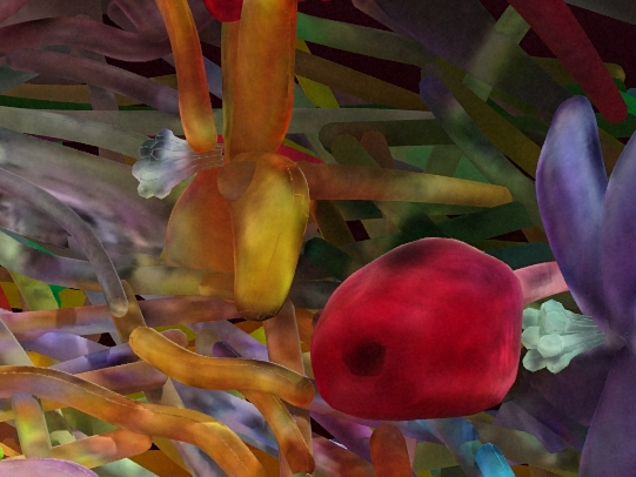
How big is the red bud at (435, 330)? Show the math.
Actual span ≈ 3.2 cm
Edge pixels: (416, 419), (456, 239)
Span in pixels = √((456 - 416)² + (419 - 239)²) = 184 px
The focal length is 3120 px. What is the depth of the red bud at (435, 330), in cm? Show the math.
Distance from the camera = focal length × actual span / span in pixels = 3120 × 3.2 / 184 = 54.3 cm
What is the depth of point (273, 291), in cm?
55.1
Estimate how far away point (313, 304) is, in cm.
59.7
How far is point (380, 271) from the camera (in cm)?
51.2
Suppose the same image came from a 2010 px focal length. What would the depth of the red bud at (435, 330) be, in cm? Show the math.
Distance from the camera = focal length × actual span / span in pixels = 2010 × 3.2 / 184 = 35.0 cm
